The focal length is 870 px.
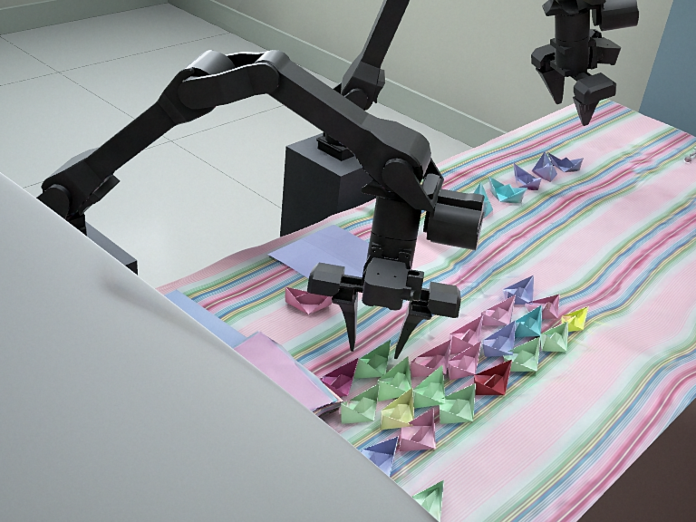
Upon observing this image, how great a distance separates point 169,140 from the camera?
250.9 cm

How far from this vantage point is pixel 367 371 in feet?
3.539

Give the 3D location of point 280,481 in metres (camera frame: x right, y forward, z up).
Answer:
(-0.042, 0.535, -0.136)

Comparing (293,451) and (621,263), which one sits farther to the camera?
(621,263)

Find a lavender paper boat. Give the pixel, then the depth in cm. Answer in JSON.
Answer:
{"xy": [494, 343], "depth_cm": 112.6}

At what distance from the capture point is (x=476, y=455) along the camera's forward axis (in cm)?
97.5

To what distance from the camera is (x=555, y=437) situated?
1018mm

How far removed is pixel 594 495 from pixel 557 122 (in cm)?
103.2

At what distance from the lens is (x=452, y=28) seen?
2.581 m

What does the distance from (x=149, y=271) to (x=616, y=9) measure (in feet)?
3.727

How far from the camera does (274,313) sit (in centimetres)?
116.6

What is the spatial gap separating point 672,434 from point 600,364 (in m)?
0.727

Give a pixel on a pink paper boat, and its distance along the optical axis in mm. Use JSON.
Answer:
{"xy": [425, 430], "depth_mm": 988}

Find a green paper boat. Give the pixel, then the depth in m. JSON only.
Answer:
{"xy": [371, 361], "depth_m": 1.089}

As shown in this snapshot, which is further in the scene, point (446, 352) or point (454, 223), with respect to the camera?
point (446, 352)

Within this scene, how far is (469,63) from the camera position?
8.473ft

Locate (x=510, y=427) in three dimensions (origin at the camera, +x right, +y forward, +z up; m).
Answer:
(0.191, 1.018, -0.196)

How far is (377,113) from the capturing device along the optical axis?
9.211ft

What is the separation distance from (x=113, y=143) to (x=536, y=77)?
1.631 metres

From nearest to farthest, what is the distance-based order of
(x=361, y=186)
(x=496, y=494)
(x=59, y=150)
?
(x=496, y=494), (x=361, y=186), (x=59, y=150)
